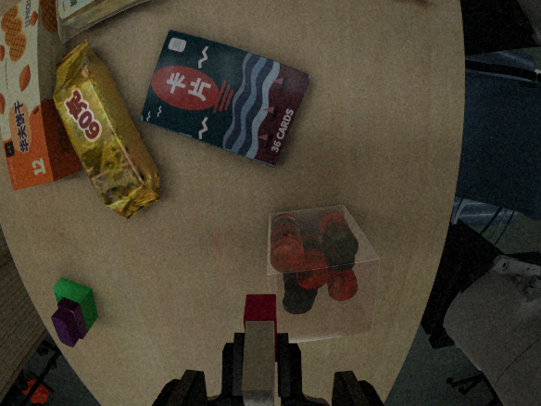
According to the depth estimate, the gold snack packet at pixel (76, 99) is 21.2 cm from the camera.
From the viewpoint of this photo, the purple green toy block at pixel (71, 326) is 28.8 cm away.
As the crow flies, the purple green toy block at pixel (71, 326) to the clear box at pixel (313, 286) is 34.1 cm.
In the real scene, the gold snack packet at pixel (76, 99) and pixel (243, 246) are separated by 24.2 cm, point to point.
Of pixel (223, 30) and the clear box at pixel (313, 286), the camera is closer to the clear box at pixel (313, 286).
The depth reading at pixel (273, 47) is 24.1 cm.
